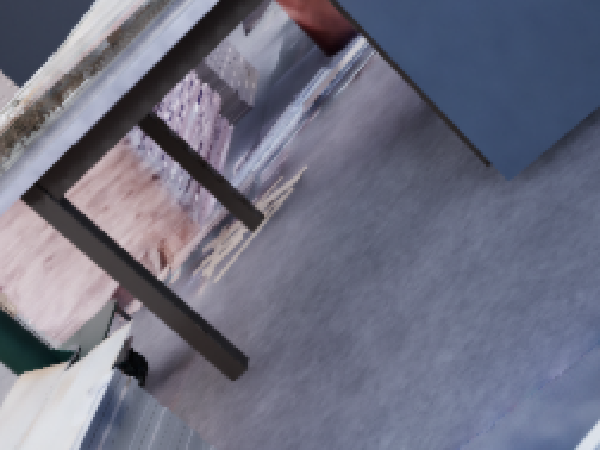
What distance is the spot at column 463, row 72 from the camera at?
243 cm
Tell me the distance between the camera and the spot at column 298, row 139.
442 cm
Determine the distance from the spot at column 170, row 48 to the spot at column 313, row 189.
119 cm
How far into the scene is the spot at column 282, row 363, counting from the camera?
288 cm
